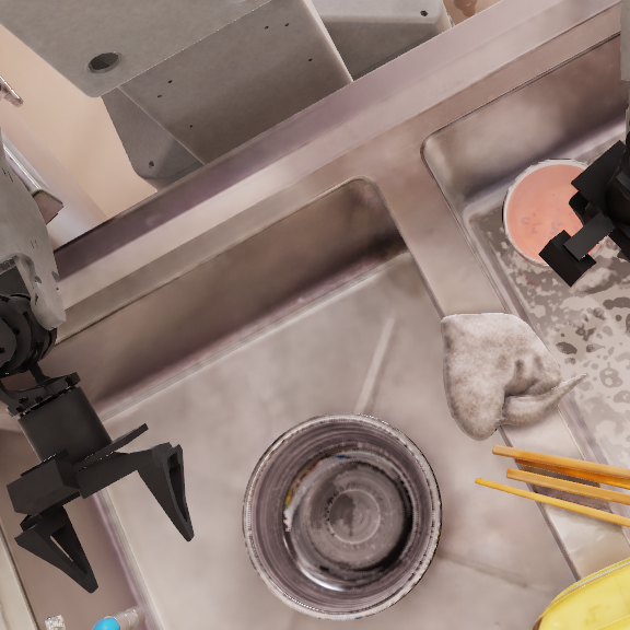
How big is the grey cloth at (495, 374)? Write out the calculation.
True span ~ 11.9 cm
Edges: (441, 320), (540, 418)
Span in the image = sqrt((540 - 441)**2 + (418 - 320)**2) = 139 px
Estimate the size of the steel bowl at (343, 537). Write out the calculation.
True span ~ 20.4 cm
Edges: (341, 412), (341, 620)
Span in the image = 620 - 412 = 208 px
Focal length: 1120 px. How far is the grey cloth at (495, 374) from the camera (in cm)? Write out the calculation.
Distance from the camera = focal length * true span / span in the image = 1120 * 11.9 / 139 = 95.9 cm
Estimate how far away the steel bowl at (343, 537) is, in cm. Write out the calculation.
Distance from the camera = focal length * true span / span in the image = 1120 * 20.4 / 208 = 109.8 cm
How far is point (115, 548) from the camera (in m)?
1.213
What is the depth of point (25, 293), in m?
0.957
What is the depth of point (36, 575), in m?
1.036
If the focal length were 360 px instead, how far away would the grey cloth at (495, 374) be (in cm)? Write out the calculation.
Distance from the camera = focal length * true span / span in the image = 360 * 11.9 / 139 = 30.8 cm
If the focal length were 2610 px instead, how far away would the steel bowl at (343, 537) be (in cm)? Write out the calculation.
Distance from the camera = focal length * true span / span in the image = 2610 * 20.4 / 208 = 256.0 cm
